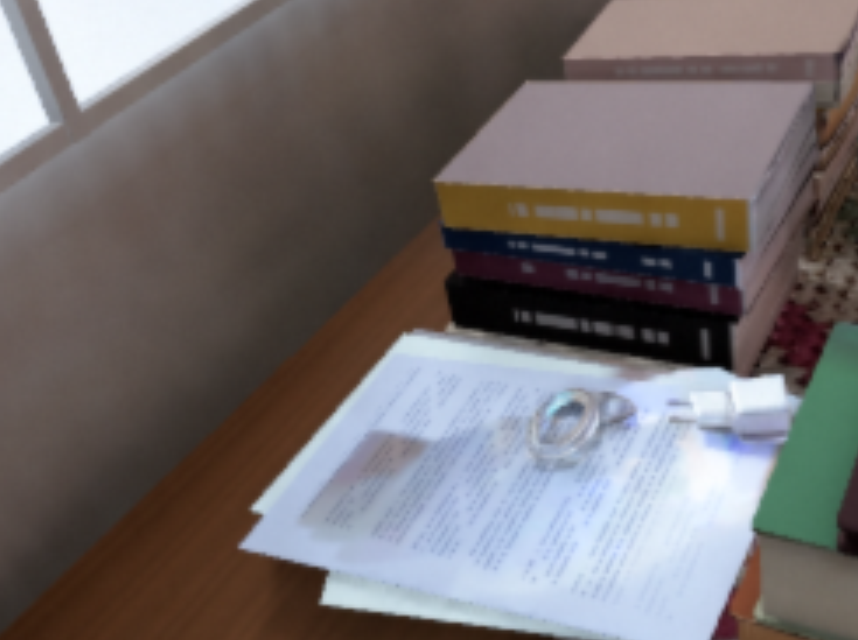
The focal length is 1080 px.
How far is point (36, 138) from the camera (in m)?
0.779
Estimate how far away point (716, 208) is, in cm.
68.6
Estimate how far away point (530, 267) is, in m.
0.806
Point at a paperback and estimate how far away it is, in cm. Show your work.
Location: (635, 145)
Edges: (449, 166), (798, 166)
Apparent size = 798 - 449 = 349 px
Actual size ~ 24.3 cm
Distance from the camera = focal length * actual size / apparent size = 1080 * 24.3 / 349 = 75.2 cm
